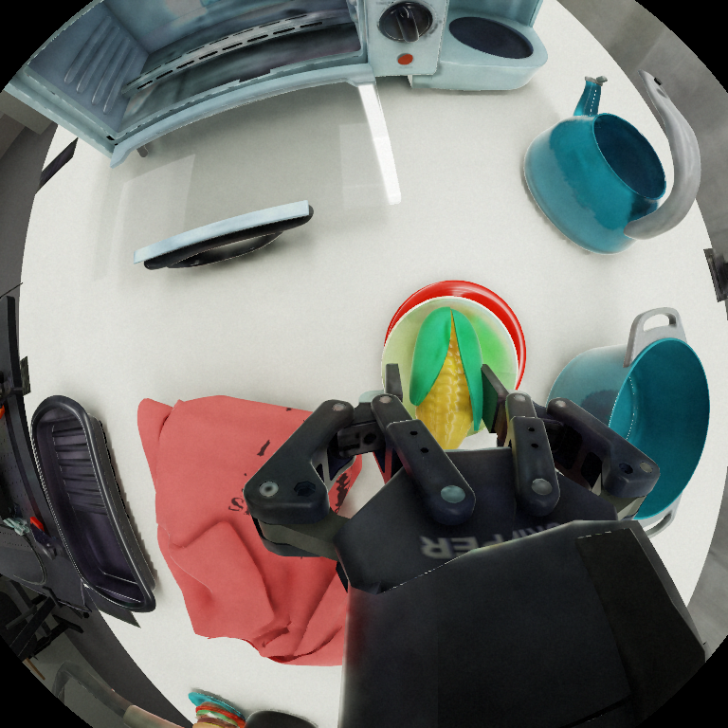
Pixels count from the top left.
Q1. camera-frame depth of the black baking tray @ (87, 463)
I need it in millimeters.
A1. 230 millimeters

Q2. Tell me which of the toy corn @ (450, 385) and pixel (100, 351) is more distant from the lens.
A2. Pixel (100, 351)

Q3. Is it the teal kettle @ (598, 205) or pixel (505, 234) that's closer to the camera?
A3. The teal kettle @ (598, 205)

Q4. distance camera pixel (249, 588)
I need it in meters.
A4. 0.152 meters

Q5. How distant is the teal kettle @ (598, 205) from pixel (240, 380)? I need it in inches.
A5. 11.4 inches

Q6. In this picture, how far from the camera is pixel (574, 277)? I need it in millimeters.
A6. 203 millimeters

